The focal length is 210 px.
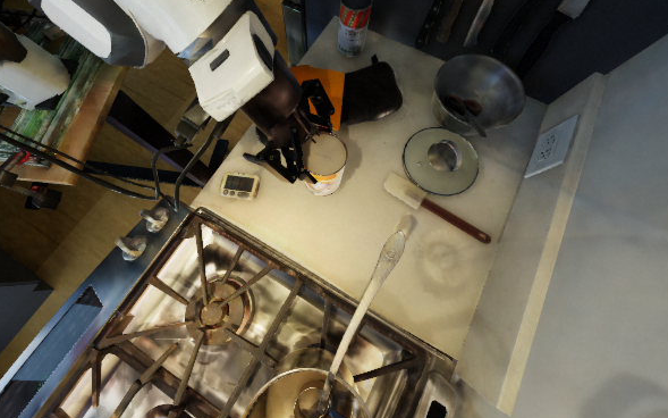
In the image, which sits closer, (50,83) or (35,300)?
(50,83)

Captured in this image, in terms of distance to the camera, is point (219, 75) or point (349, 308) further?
point (349, 308)

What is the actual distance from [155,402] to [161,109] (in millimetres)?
1859

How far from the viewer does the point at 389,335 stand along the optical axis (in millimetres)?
382

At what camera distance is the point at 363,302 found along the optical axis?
26.4cm

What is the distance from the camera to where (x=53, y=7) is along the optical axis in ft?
0.493

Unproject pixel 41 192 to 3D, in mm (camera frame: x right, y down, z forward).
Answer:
(-835, -49, 549)

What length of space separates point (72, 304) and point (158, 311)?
0.539 ft

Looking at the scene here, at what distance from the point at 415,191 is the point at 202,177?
1159 mm

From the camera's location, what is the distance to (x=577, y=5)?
1.314 feet

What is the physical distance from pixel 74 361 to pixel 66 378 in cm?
3.1

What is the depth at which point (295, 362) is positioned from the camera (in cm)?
30.0

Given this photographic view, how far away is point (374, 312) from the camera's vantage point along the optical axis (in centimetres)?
41.9

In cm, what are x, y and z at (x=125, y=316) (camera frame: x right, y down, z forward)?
(-38.3, 19.4, 36.7)

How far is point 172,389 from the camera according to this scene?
0.363 meters

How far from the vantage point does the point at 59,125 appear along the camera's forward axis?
53.6 centimetres

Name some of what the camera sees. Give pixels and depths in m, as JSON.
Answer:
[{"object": "metal mixing bowl", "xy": [489, 77], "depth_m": 0.527}, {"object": "black oven mitt", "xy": [372, 97], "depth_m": 0.497}, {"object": "glass pot lid", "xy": [436, 175], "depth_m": 0.479}, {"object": "spatula", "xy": [413, 193], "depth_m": 0.486}, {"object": "knife", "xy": [581, 0], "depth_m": 0.394}]

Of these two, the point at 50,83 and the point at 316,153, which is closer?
the point at 316,153
